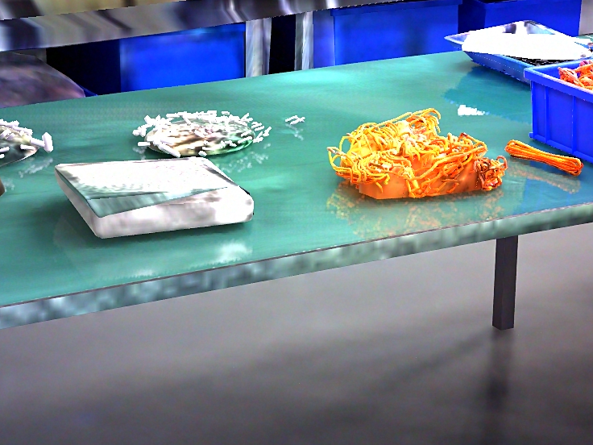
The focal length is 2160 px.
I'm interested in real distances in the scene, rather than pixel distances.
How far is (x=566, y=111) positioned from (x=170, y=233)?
3.083 ft

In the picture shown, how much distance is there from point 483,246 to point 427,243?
2133 millimetres

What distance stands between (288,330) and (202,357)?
0.280 m

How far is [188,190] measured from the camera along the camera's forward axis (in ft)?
12.477

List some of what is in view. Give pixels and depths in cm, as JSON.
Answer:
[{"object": "flat white box", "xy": [198, 189], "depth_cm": 381.2}, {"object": "orange strands", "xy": [416, 143], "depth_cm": 408.3}]

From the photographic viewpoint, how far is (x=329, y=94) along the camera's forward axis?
477.3cm

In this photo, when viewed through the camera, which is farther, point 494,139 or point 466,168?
point 494,139

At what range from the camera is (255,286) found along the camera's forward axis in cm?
564.7

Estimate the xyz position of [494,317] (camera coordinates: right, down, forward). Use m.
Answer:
(0.494, 0.236, 5.387)

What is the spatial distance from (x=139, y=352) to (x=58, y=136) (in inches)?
36.29

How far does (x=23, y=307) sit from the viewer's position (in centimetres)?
349.6

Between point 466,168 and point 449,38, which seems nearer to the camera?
point 466,168

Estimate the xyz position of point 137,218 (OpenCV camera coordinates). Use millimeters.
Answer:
(-278, -6, 3775)

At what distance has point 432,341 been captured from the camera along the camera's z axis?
17.363ft

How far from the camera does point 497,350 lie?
524.2 cm

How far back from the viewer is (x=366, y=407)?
489.7 centimetres

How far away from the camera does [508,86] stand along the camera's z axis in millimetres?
4869

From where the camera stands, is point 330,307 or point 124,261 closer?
point 124,261
